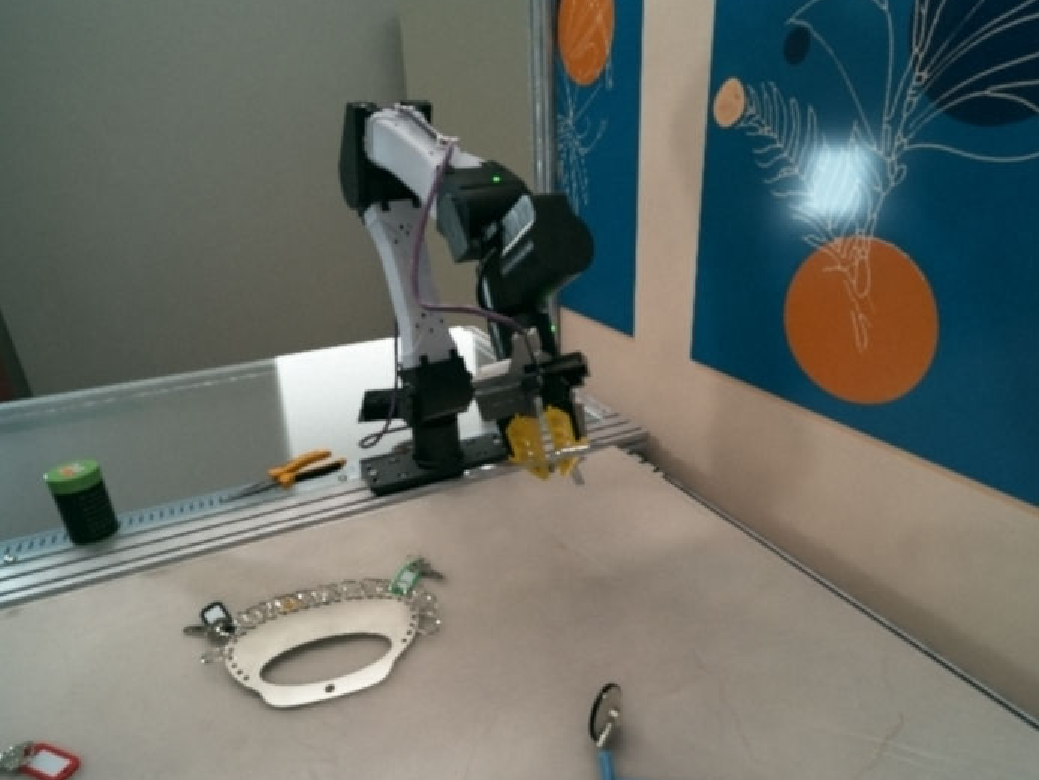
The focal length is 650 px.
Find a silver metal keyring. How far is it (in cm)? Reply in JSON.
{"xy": [324, 616], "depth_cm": 59.8}
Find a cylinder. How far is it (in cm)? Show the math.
Position in the image: (80, 494)
Endpoints: (69, 462), (95, 543)
Size in the image = √((95 − 69)² + (543 − 462)²) = 85 px
Actual size ≈ 9.5 cm
Distance from the camera = focal length × actual size ÷ size in the image = 650 × 9.5 ÷ 85 = 72.6 cm
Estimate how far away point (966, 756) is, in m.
0.456
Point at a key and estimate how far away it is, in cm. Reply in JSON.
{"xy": [51, 768], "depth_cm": 47.1}
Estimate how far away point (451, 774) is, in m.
0.458
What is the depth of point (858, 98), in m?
0.566
